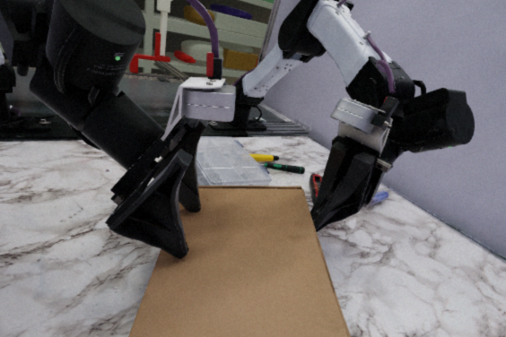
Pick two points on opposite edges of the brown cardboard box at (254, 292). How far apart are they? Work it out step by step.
True size ≈ 18.2 cm
Edges: (145, 289), (336, 295)
Size in pixels = √((336 - 145)² + (295 - 289)²) = 191 px
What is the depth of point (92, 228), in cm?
40.4
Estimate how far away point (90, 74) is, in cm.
21.2
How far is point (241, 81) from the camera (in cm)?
79.0
